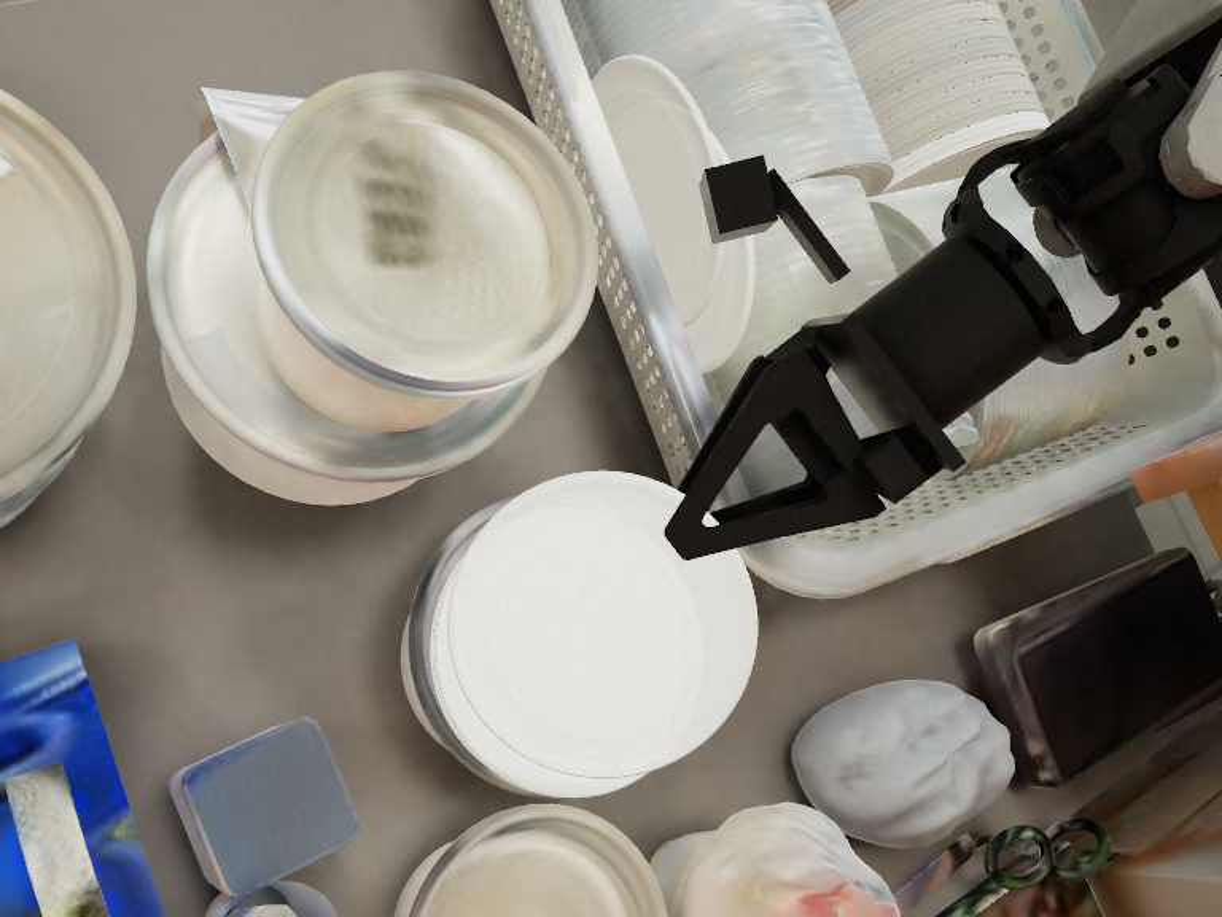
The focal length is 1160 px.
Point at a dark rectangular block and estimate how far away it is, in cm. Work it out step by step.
Location: (1138, 659)
Edge pixels: (1082, 584), (1147, 736)
Apparent span = sqrt((1147 - 1082)^2 + (736 - 584)^2) = 165 px
Actual span ≈ 9.4 cm
Depth = focal length * actual span / apparent span = 1160 * 9.4 / 165 = 66.1 cm
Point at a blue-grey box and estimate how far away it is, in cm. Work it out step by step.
Location: (236, 806)
Edge pixels: (238, 743), (293, 873)
Apparent span = sqrt((293 - 238)^2 + (873 - 743)^2) = 141 px
Actual span ≈ 5.3 cm
Depth = focal length * actual span / apparent span = 1160 * 5.3 / 141 = 43.6 cm
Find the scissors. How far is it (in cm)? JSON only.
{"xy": [922, 887], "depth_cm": 62.5}
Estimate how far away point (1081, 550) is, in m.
0.737
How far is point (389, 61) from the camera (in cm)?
62.7
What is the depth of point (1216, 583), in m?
0.750
